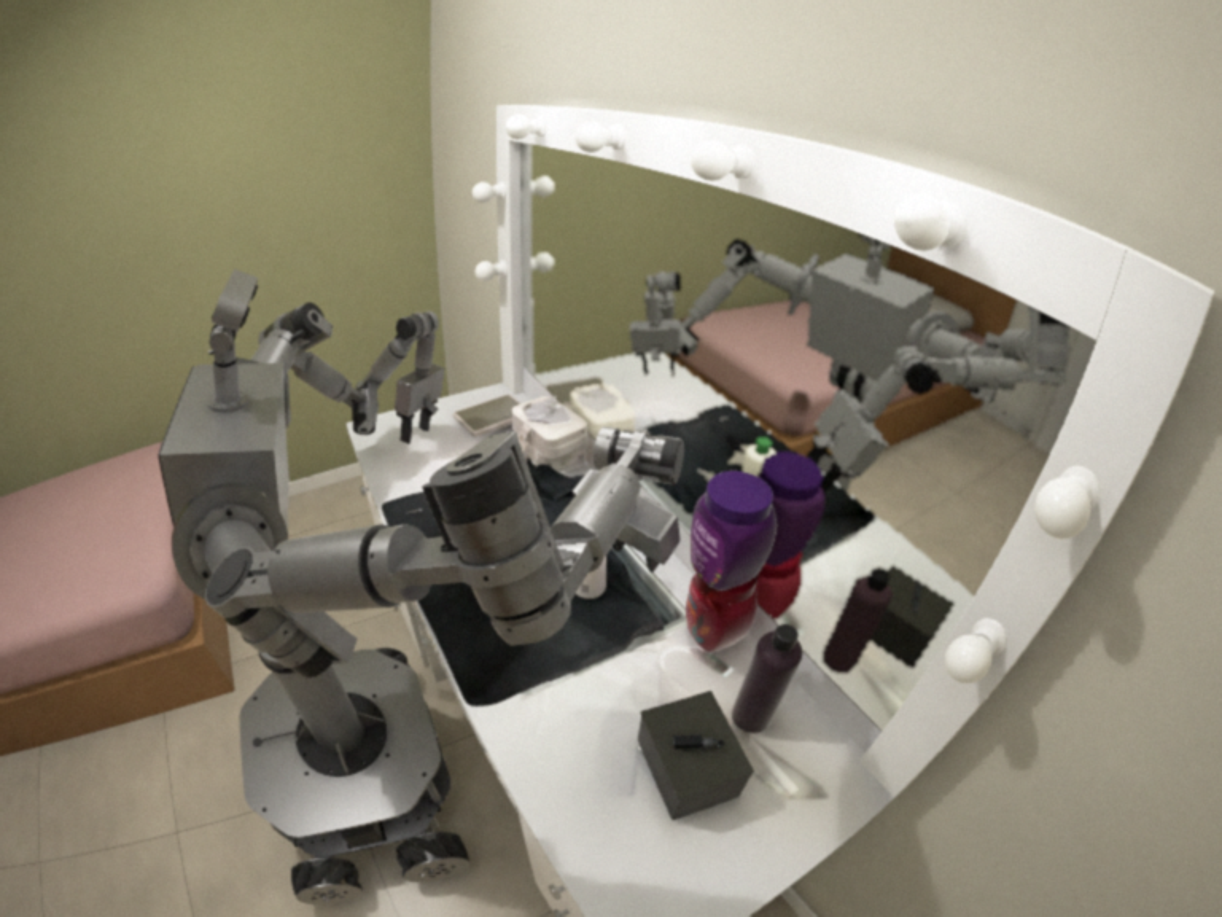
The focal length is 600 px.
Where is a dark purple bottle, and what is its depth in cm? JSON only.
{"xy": [753, 696], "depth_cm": 83.0}
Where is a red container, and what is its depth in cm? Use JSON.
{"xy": [724, 620], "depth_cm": 94.6}
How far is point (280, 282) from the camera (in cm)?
202.4
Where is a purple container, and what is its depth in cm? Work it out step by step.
Location: (739, 561)
Edges: (690, 536), (770, 553)
Span in pixels = √((770 − 690)² + (553 − 536)²) = 82 px
Physical span ≈ 12.9 cm
Distance = focal length × physical span ÷ span in pixels = 600 × 12.9 ÷ 82 = 94.4 cm
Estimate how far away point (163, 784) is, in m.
1.30
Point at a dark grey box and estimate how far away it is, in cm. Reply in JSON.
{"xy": [689, 793], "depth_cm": 70.7}
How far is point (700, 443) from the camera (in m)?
1.04
